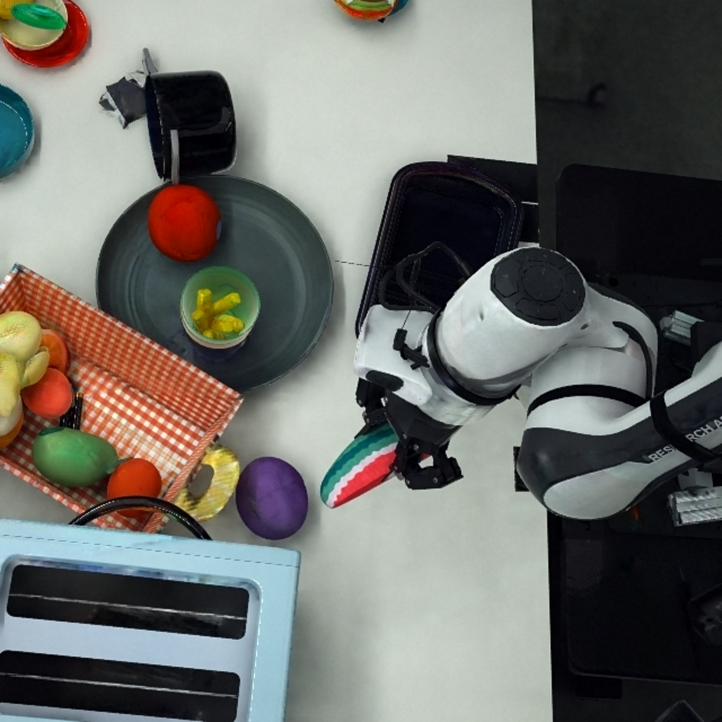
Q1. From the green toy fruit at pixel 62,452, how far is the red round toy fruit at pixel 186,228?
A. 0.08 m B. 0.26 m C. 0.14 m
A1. B. 0.26 m

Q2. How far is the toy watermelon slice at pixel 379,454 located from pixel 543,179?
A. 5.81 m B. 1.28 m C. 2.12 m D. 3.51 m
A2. B. 1.28 m

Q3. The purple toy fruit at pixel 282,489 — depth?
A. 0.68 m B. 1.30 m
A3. B. 1.30 m

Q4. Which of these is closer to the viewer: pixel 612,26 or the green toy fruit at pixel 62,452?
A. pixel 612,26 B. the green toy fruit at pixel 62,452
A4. B. the green toy fruit at pixel 62,452

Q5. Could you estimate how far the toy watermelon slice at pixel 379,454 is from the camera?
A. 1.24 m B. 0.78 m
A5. A. 1.24 m

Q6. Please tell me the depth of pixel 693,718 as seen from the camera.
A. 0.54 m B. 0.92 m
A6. B. 0.92 m

